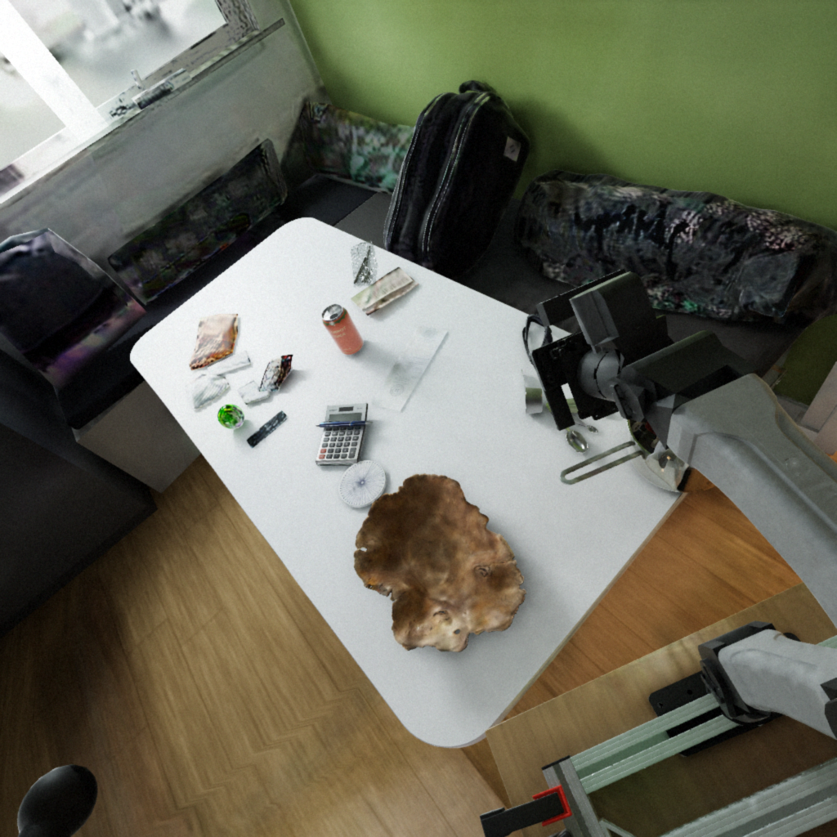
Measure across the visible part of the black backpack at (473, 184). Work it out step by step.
Physical size ≈ 35.0 cm
Endpoints: (406, 154), (510, 201)
Size in the image = √((510 − 406)² + (201 − 154)²) = 114 px
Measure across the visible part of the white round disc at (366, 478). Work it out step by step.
Physical size ≈ 10.1 cm
Endpoints: (344, 501), (380, 466)
Size in the image = √((380 − 344)² + (501 − 466)²) = 50 px
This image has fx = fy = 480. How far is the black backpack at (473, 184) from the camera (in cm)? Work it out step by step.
Depth = focal length × physical size ÷ size in the image = 480 × 35.0 ÷ 114 = 147.4 cm
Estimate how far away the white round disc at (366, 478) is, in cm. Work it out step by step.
Depth = focal length × physical size ÷ size in the image = 480 × 10.1 ÷ 50 = 97.0 cm
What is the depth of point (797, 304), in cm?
103.3
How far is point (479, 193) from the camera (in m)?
1.391
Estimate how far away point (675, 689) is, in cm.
60.3
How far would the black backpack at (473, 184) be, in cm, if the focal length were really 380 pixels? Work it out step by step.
Depth = focal length × physical size ÷ size in the image = 380 × 35.0 ÷ 114 = 116.7 cm
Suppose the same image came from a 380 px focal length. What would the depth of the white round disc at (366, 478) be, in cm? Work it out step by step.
Depth = focal length × physical size ÷ size in the image = 380 × 10.1 ÷ 50 = 76.8 cm
